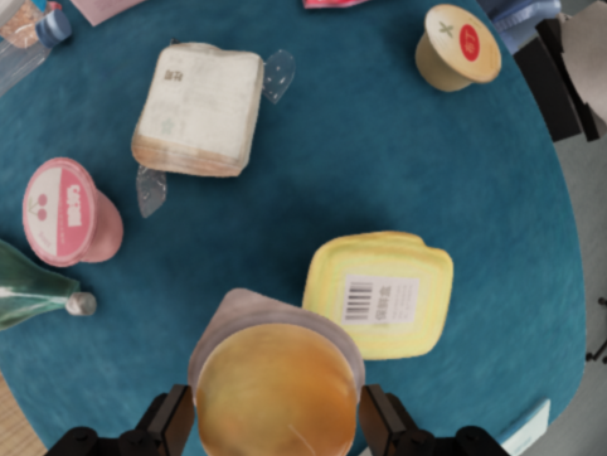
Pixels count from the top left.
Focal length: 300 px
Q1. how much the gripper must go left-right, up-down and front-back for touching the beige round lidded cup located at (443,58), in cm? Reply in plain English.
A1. Expressed in the hand's own frame, the displacement to the beige round lidded cup located at (443,58) is 13 cm to the right, 20 cm up and 6 cm forward.

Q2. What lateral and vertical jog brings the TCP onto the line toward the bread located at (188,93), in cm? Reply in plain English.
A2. The end effector points straight at the bread after shifting 6 cm to the left and 16 cm up.

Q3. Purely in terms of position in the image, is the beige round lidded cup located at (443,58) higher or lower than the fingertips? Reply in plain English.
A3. The beige round lidded cup located at (443,58) is higher in the image.

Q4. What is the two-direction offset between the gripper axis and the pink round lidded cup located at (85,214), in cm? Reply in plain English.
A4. Aligning the claw with the pink round lidded cup located at (85,214) in the end effector's frame takes 12 cm to the left and 8 cm up.

